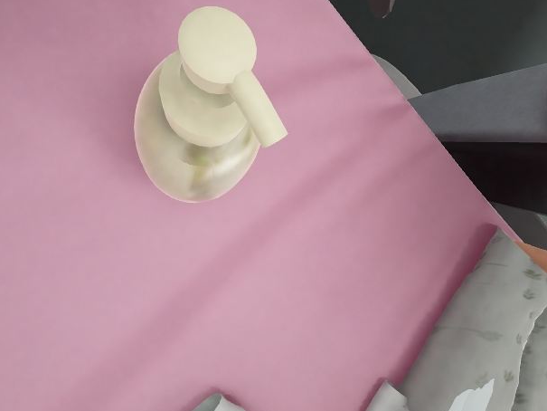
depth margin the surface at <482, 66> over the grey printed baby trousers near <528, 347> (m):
0.985
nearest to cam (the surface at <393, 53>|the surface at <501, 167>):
surface at <501, 167>
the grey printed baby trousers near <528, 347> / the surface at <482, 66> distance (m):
1.495
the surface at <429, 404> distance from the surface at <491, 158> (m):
0.311
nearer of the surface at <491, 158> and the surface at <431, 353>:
surface at <431, 353>
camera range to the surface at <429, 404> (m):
0.251
